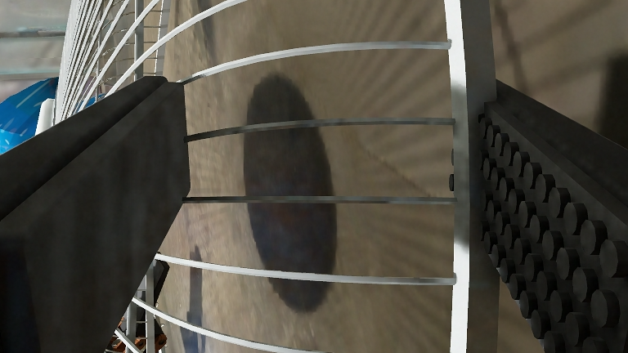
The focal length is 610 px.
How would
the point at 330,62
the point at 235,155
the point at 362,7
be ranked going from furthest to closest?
the point at 235,155 → the point at 330,62 → the point at 362,7

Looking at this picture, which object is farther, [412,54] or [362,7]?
[362,7]

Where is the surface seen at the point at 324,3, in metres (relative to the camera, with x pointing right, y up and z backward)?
(0.004, 0.064, -0.227)

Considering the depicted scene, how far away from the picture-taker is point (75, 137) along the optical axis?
0.070m

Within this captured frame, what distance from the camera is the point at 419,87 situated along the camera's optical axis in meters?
0.178

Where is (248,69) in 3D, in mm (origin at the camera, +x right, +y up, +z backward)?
(-34, 55, -314)

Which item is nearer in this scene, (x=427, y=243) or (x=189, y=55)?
(x=427, y=243)

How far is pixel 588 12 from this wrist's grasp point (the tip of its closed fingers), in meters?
0.060

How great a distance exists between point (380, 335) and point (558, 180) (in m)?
0.163

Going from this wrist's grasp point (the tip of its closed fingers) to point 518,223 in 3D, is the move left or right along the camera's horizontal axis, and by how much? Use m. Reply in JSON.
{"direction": "right", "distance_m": 0.024}

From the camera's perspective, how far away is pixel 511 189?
76 mm

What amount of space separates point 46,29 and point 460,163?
0.844 m

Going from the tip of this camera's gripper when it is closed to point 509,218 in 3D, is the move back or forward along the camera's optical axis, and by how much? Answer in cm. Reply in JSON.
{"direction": "back", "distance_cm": 3.2}

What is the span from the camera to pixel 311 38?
9.46 inches

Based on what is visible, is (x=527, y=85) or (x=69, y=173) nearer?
(x=69, y=173)

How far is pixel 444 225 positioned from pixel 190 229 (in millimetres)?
341

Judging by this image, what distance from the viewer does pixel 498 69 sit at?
147mm

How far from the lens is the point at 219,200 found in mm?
99

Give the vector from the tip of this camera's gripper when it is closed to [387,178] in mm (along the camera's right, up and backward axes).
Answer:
(23, -8, -89)

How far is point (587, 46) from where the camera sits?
0.123 metres

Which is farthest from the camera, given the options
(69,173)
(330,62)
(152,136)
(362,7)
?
(330,62)

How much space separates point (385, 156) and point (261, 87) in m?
0.117

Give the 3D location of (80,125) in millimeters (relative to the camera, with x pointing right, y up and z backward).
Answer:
(-29, 6, -75)

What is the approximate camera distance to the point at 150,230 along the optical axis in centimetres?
8.5

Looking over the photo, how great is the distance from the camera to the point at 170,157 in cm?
9.6

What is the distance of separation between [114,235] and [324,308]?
0.653ft

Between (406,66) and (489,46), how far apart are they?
0.090 meters
